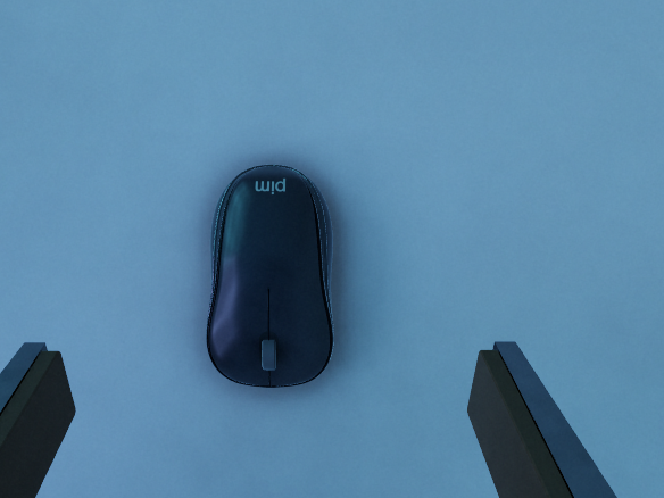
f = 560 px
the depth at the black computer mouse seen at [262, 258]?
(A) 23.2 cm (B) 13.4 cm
(A)
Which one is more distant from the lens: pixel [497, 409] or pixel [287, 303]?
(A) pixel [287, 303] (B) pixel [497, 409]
(A)
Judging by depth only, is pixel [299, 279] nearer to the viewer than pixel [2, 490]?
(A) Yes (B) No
(B)
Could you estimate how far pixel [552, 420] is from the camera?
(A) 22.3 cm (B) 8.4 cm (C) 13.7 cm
(B)
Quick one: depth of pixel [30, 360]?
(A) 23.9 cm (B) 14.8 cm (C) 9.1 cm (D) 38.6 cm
(C)
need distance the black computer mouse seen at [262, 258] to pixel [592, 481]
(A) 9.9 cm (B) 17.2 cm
(B)
